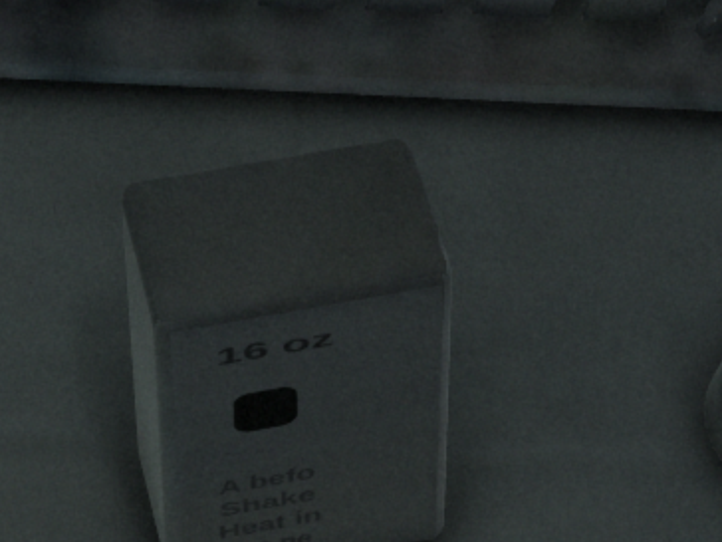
Which is nearer in depth, the spot at (x=262, y=98) or the carton near (x=328, y=320)?
the carton near (x=328, y=320)
Depth-wise, which is further back, the spot at (x=443, y=26) or the spot at (x=225, y=497)?
the spot at (x=443, y=26)
Going by depth from the camera, is the spot at (x=22, y=330) the nearer one relative to the spot at (x=254, y=286)?
no
Depth to the spot at (x=203, y=318), please.
73.5 centimeters
How far into the scene is the spot at (x=183, y=495), counting from the camera?
77.8 centimeters
The spot at (x=225, y=497) is how far from the spot at (x=183, y=495)?
1.0 centimeters
